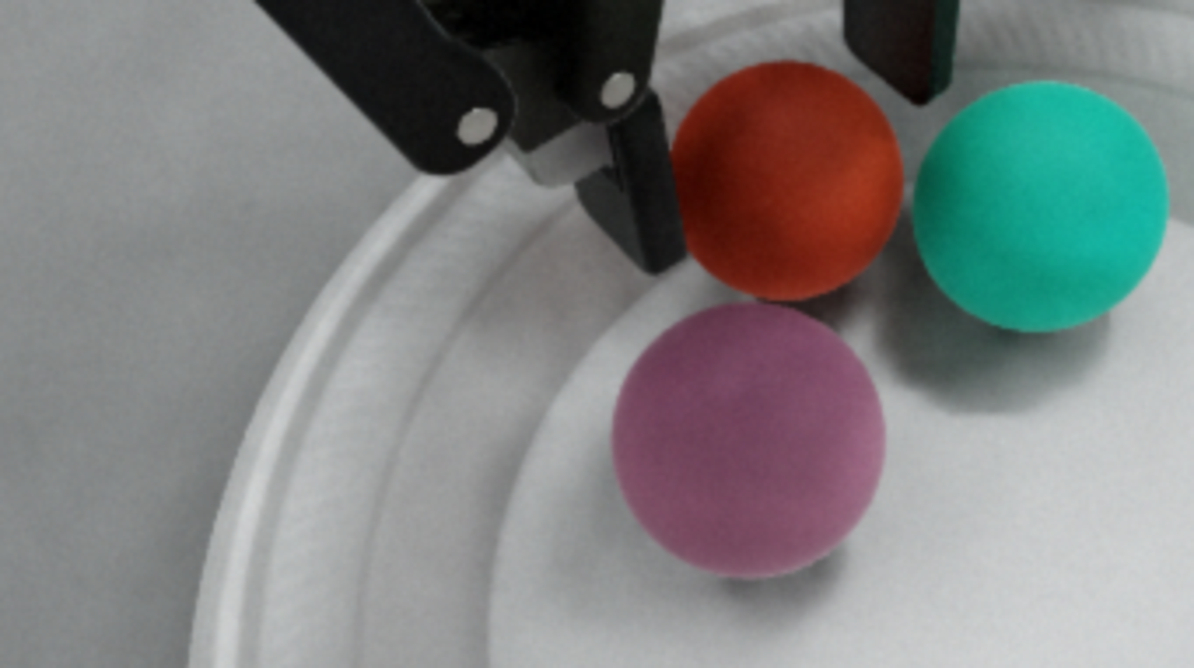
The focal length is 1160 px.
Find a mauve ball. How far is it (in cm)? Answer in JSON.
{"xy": [800, 463], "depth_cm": 15.0}
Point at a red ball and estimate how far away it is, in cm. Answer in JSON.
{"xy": [768, 141], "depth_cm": 17.6}
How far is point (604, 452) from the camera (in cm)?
19.3
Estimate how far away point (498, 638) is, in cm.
17.6
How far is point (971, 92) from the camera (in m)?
0.217
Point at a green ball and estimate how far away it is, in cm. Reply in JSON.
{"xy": [1020, 169], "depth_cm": 17.0}
